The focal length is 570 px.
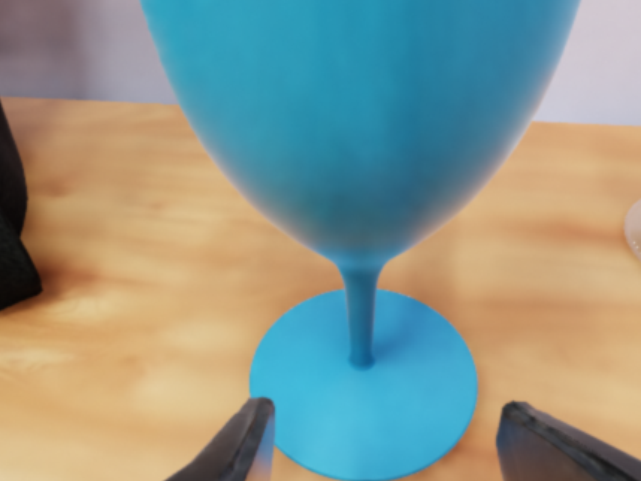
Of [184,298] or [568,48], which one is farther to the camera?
[568,48]

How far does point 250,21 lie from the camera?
7.5cm

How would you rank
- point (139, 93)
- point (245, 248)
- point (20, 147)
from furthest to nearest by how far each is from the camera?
point (139, 93), point (20, 147), point (245, 248)

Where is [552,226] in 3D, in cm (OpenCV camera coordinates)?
(9.8, -0.6, 24.2)

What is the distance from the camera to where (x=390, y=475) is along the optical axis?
0.534ft

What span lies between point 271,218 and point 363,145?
35mm

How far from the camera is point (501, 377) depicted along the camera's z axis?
0.618 ft

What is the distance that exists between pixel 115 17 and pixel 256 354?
0.798 feet

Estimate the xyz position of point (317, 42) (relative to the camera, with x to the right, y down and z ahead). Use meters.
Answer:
(0.000, -0.026, 0.075)

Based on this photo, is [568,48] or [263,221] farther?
[568,48]

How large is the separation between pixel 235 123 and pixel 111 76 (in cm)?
31.2

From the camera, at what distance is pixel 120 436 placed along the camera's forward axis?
18.0cm

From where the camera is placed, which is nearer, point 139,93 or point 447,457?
point 447,457

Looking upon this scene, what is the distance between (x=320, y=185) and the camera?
95mm

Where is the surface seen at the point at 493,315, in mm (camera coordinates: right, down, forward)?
(63, 28, 208)

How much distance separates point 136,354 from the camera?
20.4cm

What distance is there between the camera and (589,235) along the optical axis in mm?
237

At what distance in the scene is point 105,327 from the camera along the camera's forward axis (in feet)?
0.701

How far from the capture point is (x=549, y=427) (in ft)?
0.333

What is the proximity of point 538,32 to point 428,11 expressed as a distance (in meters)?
0.021

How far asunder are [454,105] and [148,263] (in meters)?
0.183

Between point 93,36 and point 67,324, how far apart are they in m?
0.210

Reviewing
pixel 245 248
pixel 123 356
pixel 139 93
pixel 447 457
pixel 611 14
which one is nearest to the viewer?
pixel 447 457
